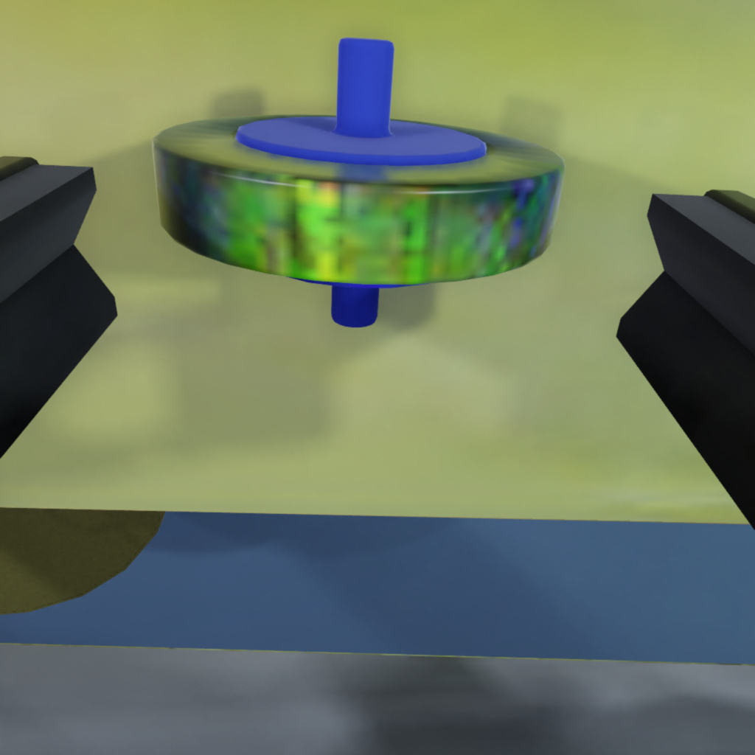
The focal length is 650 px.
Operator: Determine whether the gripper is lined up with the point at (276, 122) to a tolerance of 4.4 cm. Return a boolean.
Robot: True
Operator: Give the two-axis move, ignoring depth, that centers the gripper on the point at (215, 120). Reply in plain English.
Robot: Jog 2.6 cm left and 1.4 cm up.
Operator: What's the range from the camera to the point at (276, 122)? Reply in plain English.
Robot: About 10.4 cm.
